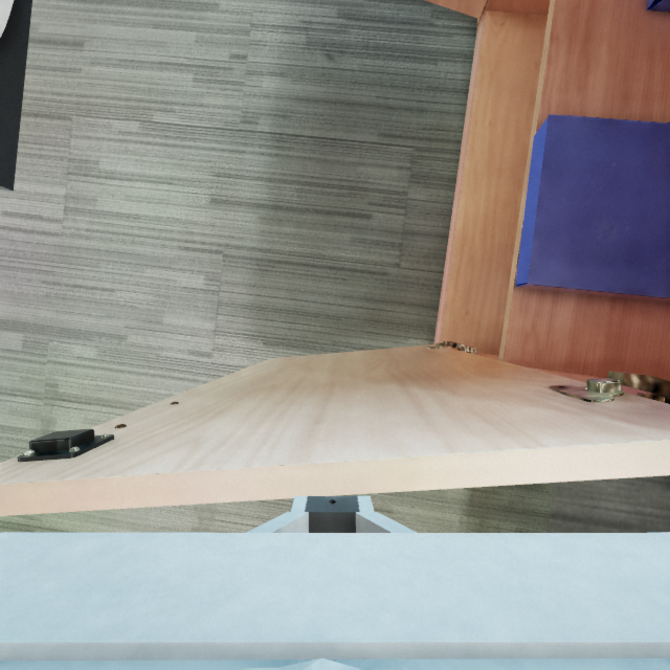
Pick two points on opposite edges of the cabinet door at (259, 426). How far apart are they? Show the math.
True size ≈ 43.0 cm
Opposite edges: (29, 441), (664, 402)
Size in pixels = √((664 − 29)² + (441 − 402)²) = 636 px
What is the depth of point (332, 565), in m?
0.081
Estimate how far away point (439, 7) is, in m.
1.026
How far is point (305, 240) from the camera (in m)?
1.063
